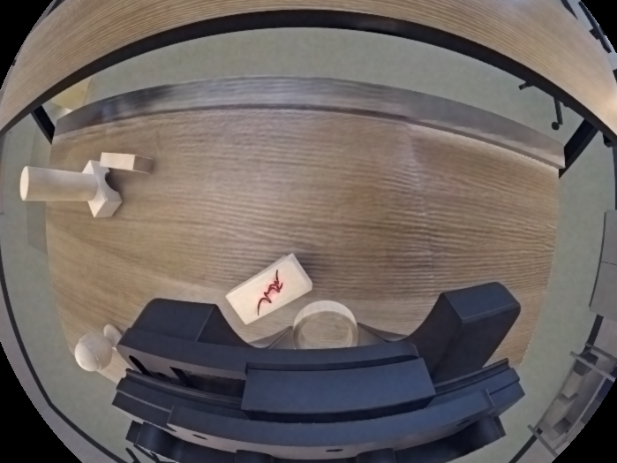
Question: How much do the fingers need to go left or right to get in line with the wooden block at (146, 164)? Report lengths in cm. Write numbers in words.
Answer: Left by eighteen centimetres

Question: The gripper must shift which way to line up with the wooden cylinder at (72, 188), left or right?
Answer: Left

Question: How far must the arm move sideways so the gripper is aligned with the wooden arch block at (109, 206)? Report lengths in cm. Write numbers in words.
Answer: Left by twenty-three centimetres

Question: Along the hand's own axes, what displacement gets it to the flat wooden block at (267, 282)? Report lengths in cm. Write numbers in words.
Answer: Left by four centimetres / up by two centimetres / forward by three centimetres

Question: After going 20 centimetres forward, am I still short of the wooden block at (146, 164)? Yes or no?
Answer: No

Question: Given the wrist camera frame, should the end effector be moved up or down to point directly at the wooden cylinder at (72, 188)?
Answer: Up

